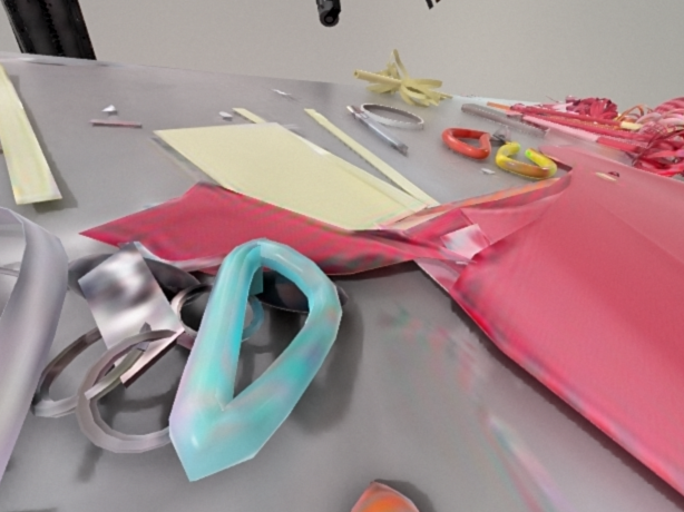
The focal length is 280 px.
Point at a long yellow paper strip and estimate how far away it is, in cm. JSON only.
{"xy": [33, 170], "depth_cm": 11.8}
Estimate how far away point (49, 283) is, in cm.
6.3
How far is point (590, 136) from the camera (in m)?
0.518
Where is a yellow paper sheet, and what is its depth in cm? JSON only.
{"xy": [275, 151], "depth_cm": 19.0}
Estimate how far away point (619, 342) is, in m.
0.094
